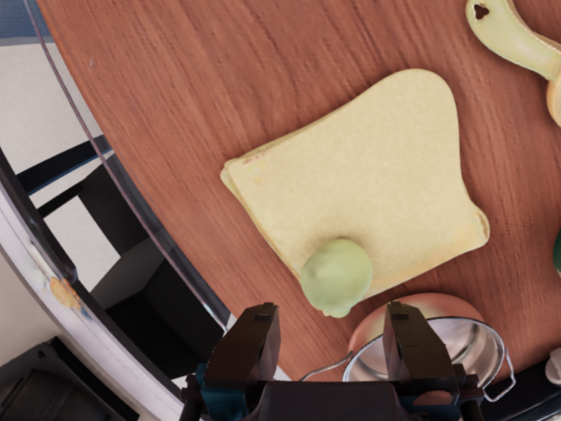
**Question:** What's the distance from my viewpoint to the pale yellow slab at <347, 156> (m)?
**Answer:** 0.161

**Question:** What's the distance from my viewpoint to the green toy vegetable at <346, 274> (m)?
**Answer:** 0.156

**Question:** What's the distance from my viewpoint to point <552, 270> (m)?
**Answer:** 0.179

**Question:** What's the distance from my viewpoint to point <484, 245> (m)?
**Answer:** 0.179

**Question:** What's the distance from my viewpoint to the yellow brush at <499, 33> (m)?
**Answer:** 0.126

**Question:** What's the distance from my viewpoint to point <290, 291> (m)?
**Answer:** 0.206

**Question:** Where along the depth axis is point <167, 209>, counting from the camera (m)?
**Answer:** 0.195

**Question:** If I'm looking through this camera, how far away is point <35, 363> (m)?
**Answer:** 0.236

